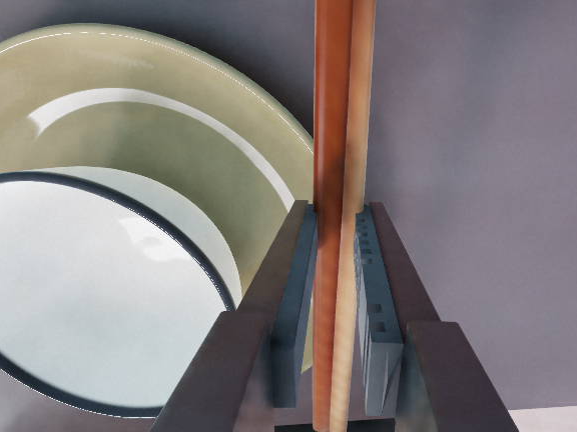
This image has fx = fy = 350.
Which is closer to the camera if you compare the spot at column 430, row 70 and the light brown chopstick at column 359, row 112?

the light brown chopstick at column 359, row 112

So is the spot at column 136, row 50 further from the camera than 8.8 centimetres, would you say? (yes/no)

yes

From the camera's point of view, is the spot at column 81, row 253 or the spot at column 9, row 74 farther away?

the spot at column 81, row 253

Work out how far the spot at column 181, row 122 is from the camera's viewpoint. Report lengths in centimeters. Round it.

16 centimetres

